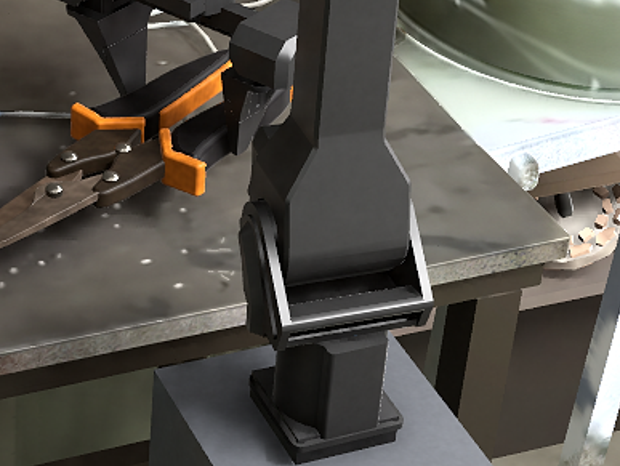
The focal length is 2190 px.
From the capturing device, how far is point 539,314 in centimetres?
234.3

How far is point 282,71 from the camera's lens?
1241 millimetres

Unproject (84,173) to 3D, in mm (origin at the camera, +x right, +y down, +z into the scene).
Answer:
(-133, -35, 1291)

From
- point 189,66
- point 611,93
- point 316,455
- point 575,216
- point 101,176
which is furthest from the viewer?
point 575,216

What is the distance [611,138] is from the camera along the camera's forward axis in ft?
4.905

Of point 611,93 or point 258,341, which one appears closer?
point 258,341

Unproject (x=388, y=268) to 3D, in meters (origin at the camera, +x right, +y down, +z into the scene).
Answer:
(0.041, 0.018, 1.129)

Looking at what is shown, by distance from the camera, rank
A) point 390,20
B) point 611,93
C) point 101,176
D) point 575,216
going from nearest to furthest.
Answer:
point 390,20 < point 101,176 < point 611,93 < point 575,216

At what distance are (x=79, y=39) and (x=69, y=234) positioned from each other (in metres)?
0.233

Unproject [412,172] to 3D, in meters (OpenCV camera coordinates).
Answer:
(0.065, -0.039, 1.387)

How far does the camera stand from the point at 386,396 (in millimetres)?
1175

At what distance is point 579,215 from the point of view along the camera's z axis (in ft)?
7.258

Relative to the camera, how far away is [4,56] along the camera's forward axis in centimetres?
146.2

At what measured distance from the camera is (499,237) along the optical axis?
133.3 centimetres

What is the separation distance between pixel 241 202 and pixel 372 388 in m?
0.242

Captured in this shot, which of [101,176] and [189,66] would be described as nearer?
[101,176]

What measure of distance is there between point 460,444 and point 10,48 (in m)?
0.475

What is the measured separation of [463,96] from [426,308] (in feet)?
1.311

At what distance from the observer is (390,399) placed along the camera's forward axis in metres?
1.173

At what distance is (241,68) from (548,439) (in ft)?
4.240

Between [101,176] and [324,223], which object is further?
[101,176]

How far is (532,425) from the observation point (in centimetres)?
244.1

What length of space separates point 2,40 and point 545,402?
1.106 meters
